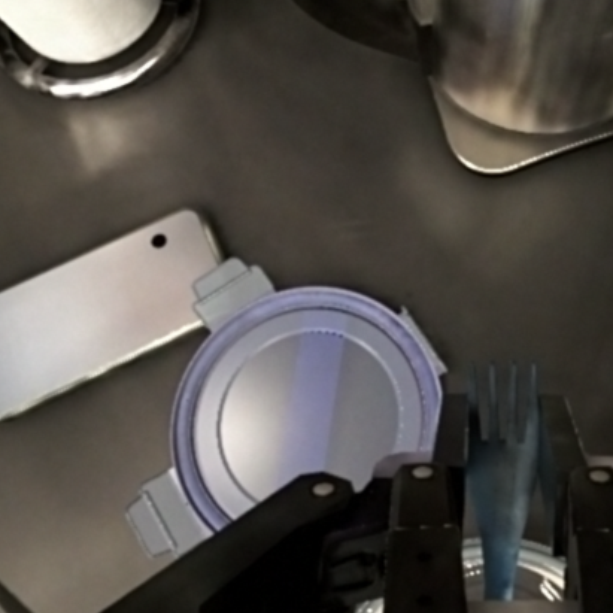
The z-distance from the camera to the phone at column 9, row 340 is 441mm.
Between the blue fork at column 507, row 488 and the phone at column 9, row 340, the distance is 339mm.
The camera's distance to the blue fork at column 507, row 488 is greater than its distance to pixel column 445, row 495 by 49mm.
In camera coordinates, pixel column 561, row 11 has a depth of 277mm.
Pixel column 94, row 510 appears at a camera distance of 419mm.
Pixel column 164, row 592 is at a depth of 114mm.
